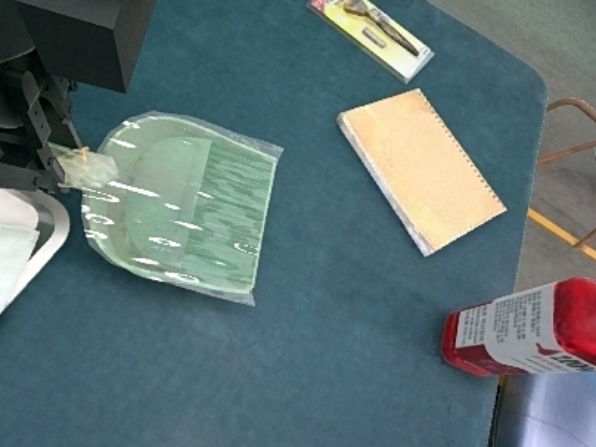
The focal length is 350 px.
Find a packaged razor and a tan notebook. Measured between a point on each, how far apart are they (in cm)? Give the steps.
Packaged razor: at (368, 16), depth ≈ 52.7 cm
Tan notebook: at (431, 154), depth ≈ 45.5 cm
Gap across the image ≈ 24.0 cm
Depth gap = 52.7 - 45.5 = 7.2 cm
Total distance = sqrt(gap across the image^2 + depth gap^2) = sqrt(24.0^2 + 7.2^2) = 25.1 cm
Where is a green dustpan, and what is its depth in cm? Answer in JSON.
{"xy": [174, 207], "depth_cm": 27.0}
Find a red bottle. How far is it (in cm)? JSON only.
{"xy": [556, 341], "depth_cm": 25.4}
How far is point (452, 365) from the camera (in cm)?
37.3
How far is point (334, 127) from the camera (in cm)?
44.5
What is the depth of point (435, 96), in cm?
52.0
